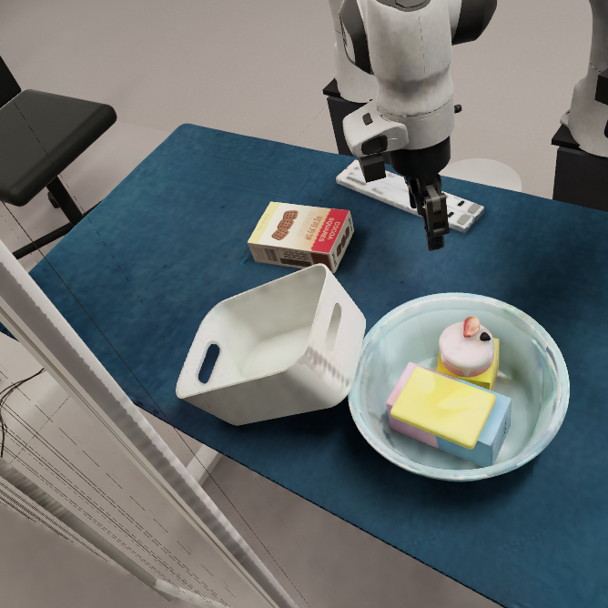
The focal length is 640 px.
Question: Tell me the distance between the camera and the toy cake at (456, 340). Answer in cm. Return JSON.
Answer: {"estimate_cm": 79.0}

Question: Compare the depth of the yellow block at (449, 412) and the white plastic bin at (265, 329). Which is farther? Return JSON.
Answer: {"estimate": "white plastic bin"}

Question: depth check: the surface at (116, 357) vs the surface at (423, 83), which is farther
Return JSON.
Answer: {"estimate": "surface at (116, 357)"}

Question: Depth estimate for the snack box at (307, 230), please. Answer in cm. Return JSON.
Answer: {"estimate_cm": 104.9}

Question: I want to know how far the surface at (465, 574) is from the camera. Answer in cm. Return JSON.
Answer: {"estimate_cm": 71.3}

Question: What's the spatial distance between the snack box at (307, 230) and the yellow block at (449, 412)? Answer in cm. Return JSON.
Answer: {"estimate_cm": 42.1}

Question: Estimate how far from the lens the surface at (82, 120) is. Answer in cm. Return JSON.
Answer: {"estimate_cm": 200.7}

